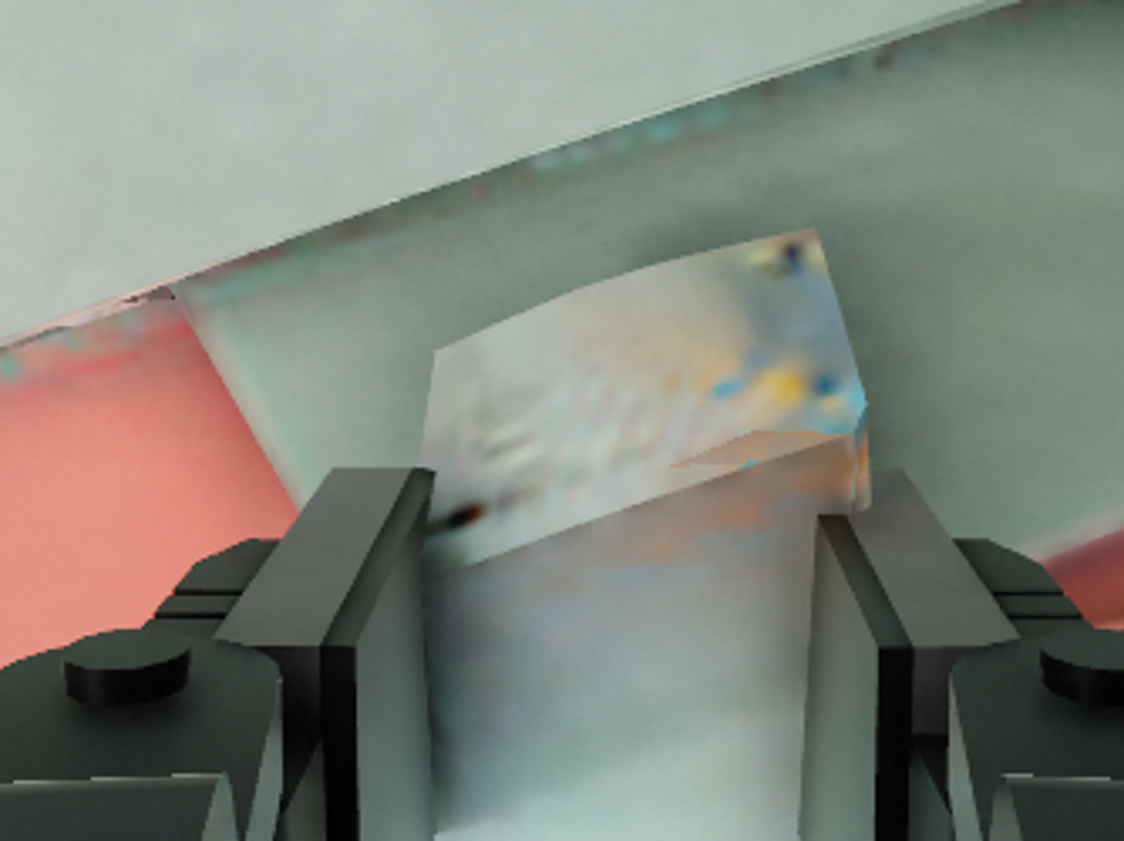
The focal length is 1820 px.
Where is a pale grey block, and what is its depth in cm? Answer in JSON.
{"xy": [641, 775], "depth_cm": 11.0}
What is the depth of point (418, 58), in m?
0.124
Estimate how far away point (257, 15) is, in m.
0.122
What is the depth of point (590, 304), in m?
0.122
